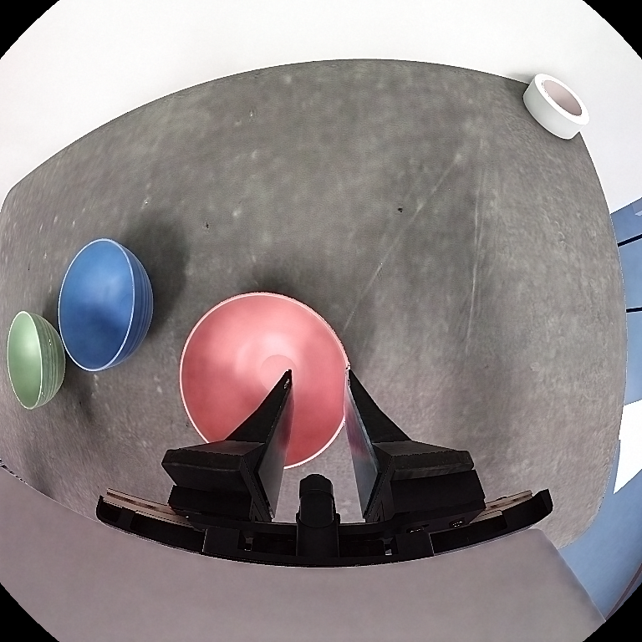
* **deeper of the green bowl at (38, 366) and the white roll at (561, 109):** the green bowl
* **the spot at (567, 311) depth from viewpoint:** 26 cm
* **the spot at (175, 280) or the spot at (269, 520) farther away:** the spot at (175, 280)
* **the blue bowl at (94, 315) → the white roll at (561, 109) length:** 71 cm
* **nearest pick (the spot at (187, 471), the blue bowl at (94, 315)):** the spot at (187, 471)
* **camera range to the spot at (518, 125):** 27 cm
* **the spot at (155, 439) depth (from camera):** 30 cm
